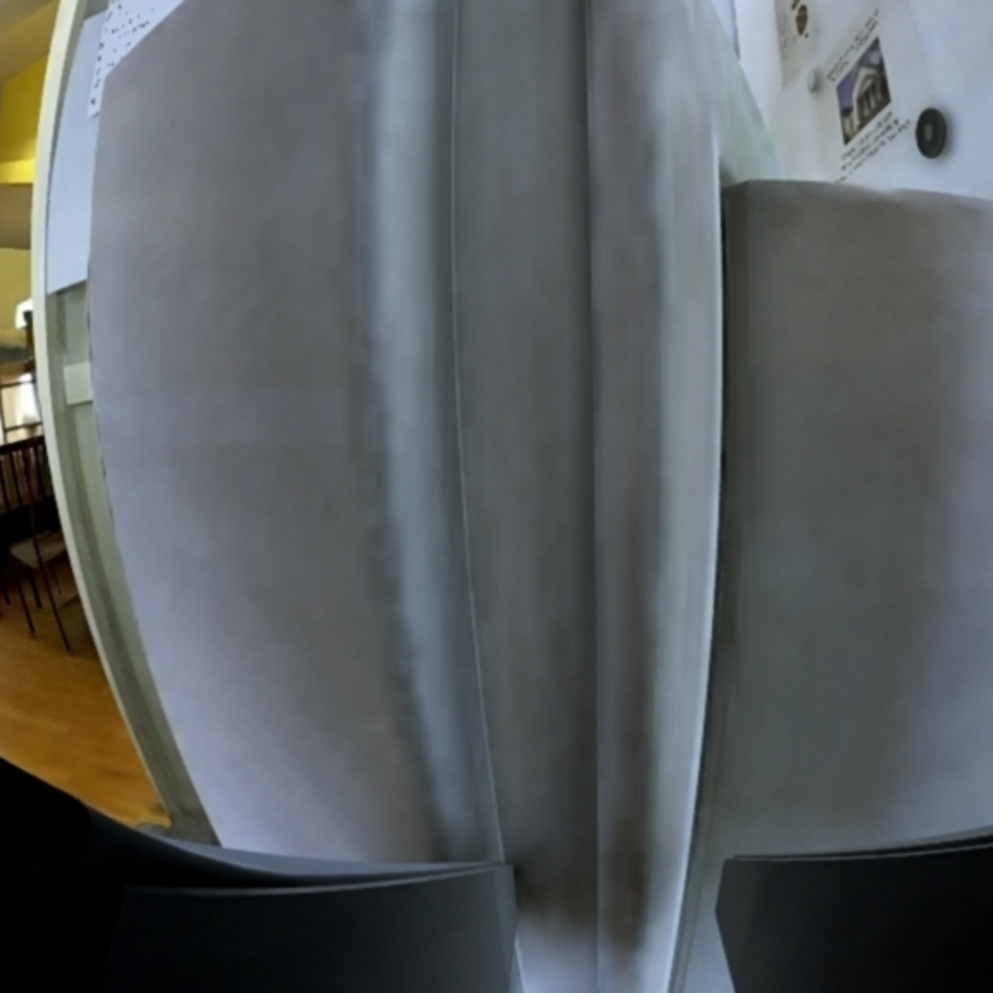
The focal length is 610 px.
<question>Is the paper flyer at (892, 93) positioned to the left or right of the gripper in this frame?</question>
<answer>right</answer>
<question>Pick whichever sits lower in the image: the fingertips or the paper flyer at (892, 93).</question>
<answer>the fingertips</answer>
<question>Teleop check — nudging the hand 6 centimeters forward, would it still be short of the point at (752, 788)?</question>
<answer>no</answer>
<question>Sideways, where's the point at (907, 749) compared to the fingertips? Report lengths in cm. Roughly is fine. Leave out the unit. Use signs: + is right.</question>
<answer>+5</answer>
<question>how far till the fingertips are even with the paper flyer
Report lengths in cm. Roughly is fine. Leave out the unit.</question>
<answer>26</answer>
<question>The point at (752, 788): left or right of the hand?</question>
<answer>right</answer>
